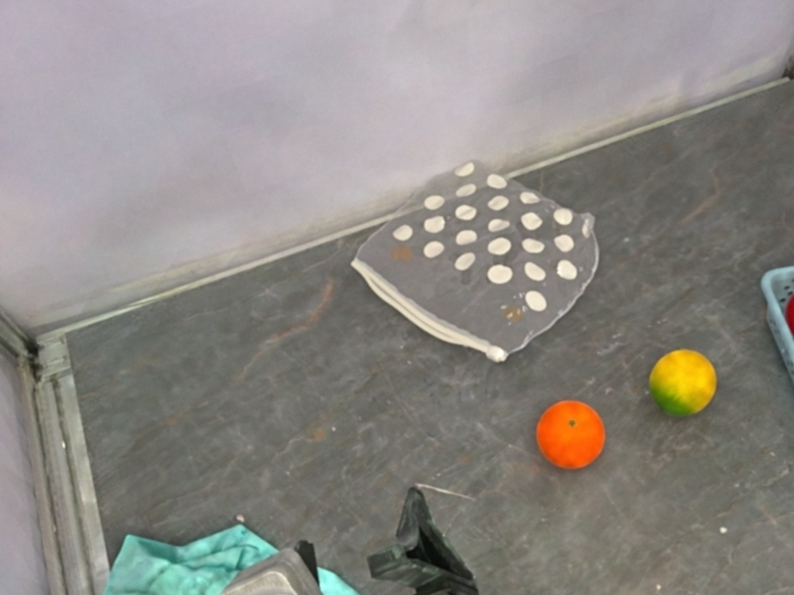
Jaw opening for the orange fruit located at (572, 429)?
Something like 8 cm.

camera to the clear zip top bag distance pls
Estimated at 109 cm.

